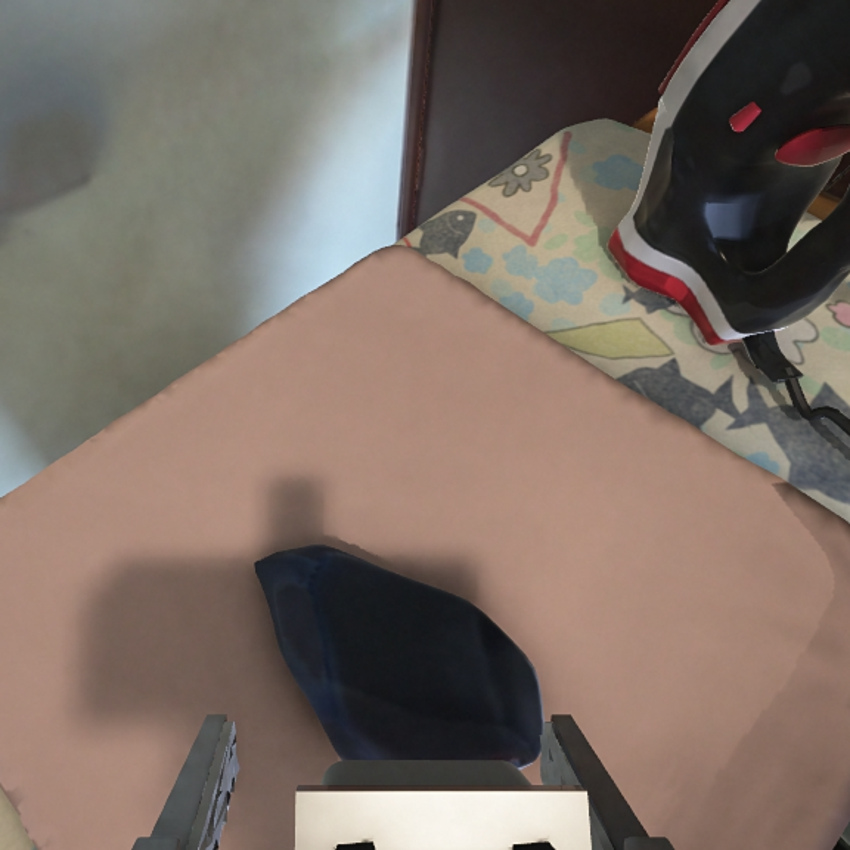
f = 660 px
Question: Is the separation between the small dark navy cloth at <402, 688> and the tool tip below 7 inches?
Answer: Yes.

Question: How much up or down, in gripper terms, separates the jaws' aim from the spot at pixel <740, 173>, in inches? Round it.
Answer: 6 up

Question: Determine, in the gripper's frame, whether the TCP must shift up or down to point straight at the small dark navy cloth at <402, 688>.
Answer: down

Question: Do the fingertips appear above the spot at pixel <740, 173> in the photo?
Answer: No.

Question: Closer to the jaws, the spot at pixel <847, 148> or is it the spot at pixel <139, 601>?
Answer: spot at pixel <139, 601>

